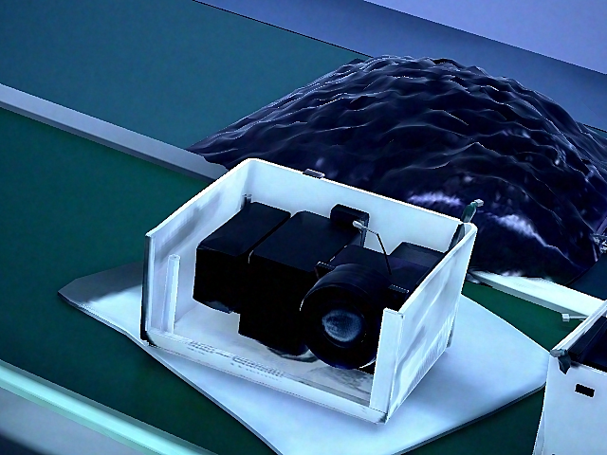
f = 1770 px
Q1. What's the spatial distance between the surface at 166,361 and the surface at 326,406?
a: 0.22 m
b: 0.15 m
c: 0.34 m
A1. b

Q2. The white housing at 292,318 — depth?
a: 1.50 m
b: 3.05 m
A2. a

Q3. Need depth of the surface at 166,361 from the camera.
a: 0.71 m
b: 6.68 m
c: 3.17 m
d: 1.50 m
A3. d

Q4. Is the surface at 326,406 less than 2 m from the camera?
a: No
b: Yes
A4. b

